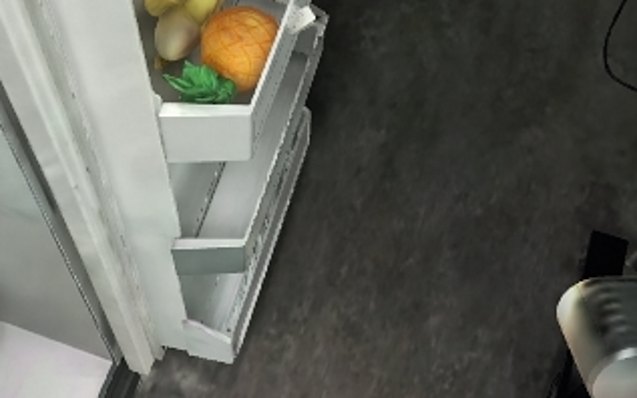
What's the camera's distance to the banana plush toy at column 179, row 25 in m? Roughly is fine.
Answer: 1.0
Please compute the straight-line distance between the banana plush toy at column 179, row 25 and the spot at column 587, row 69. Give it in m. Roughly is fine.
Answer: 1.4
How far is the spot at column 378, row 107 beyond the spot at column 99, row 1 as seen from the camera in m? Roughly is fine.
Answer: 1.3
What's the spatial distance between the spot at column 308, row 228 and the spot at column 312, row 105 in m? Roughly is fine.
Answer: 0.3
